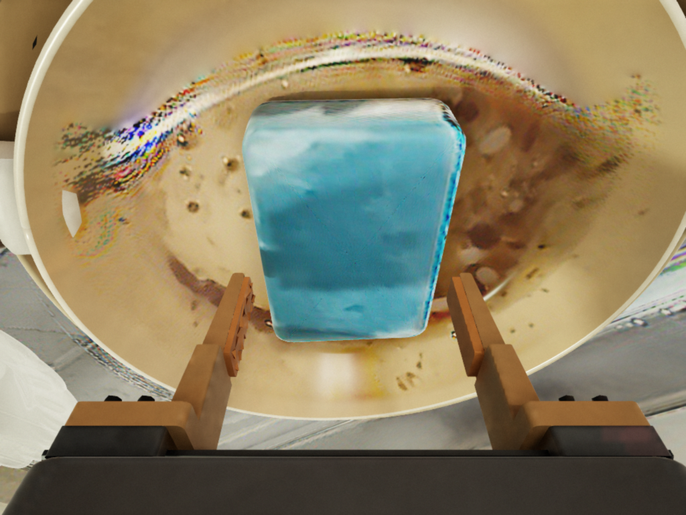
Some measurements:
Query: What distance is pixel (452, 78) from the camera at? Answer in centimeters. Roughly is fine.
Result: 14 cm.
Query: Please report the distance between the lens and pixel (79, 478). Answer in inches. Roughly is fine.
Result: 3 in.
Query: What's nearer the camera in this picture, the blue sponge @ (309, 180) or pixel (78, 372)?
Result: The blue sponge @ (309, 180).
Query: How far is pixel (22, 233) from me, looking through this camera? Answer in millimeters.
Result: 136 mm.
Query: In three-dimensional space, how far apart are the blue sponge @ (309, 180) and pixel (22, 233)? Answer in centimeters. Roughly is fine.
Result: 10 cm.
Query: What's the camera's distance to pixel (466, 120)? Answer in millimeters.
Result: 153 mm.
